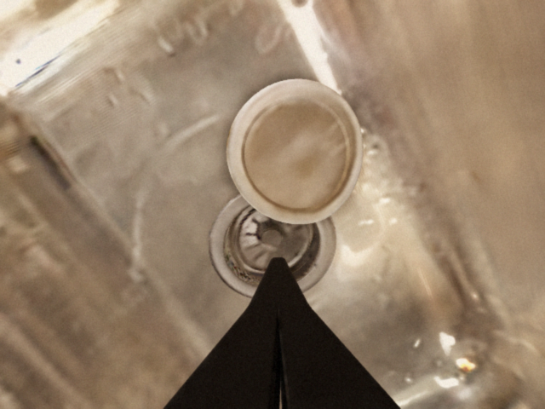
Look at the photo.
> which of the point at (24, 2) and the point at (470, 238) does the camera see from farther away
the point at (470, 238)
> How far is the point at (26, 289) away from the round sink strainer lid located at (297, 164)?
18.8cm
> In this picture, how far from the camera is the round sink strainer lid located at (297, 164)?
21.1cm
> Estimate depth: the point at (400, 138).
20.7cm
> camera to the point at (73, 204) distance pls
20.8cm
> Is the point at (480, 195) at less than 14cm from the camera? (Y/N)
N
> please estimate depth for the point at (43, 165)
20.0cm
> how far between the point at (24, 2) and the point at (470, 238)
30.8cm
